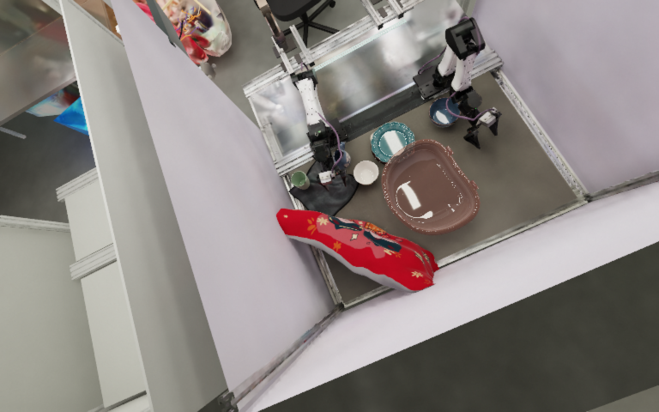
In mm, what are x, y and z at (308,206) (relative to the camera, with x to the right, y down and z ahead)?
(-107, 2, 1477)

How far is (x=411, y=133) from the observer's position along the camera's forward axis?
139.1cm

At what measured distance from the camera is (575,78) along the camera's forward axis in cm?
108.2

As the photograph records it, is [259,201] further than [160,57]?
Yes

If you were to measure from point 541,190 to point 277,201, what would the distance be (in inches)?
45.62

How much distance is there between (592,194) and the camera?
121.9cm

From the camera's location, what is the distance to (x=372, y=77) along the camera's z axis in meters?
1.537

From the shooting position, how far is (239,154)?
3.580 ft

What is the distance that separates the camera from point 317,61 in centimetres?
162.6

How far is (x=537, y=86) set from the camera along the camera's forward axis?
1.276 m

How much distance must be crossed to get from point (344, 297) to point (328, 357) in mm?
766

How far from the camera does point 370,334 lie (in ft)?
2.106

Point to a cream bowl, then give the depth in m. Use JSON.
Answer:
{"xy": [361, 175], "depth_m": 1.444}

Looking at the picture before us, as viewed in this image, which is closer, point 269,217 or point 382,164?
point 269,217

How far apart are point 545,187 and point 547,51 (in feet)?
1.793

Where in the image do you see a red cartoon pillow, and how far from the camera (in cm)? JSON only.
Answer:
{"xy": [391, 258], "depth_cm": 106.9}

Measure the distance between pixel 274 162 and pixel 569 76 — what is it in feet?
4.315

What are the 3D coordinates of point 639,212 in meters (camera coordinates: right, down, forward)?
(0.664, 0.014, 0.624)

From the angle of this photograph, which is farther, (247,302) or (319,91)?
(319,91)

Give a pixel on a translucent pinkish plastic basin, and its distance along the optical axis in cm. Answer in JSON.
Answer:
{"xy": [411, 173], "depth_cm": 139.6}
